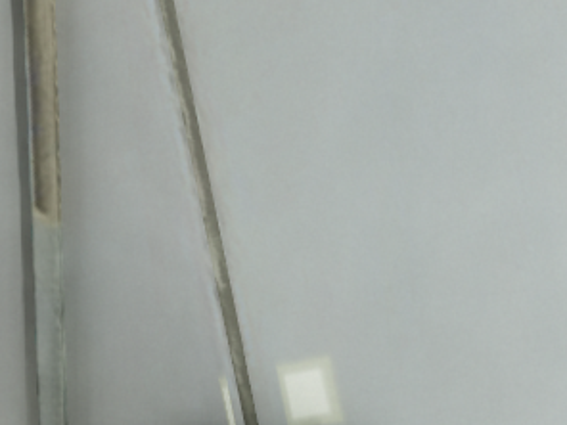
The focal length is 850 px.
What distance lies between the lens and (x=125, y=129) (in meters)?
0.15

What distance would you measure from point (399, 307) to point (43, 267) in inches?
2.52

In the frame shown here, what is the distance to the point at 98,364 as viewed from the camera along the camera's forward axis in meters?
0.15

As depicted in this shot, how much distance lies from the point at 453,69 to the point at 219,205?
4.8 centimetres

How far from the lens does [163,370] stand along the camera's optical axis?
0.15 metres

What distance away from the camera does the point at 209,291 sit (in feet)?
0.51

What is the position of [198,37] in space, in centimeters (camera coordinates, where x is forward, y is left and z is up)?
(15.2, 1.5, 3.1)

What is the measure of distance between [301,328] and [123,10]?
6.4 centimetres

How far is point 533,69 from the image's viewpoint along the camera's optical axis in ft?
0.49

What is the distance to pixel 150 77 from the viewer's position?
0.15 meters

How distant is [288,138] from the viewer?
0.500ft

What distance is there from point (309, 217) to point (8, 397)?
0.07 metres

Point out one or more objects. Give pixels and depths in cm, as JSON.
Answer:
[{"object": "wooden chopstick", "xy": [50, 207], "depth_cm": 15.0}]

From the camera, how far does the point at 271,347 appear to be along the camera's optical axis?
154mm

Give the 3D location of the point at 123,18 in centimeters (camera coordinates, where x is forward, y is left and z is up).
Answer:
(15.2, 2.8, 3.4)
